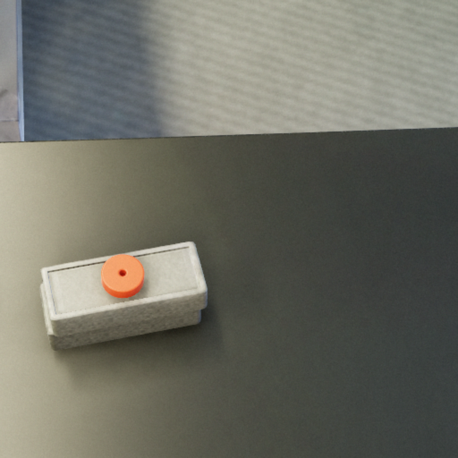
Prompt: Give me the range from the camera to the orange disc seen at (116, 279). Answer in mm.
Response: 811 mm

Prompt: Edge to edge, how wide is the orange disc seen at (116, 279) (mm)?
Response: 33 mm

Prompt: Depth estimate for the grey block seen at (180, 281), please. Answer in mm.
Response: 830 mm

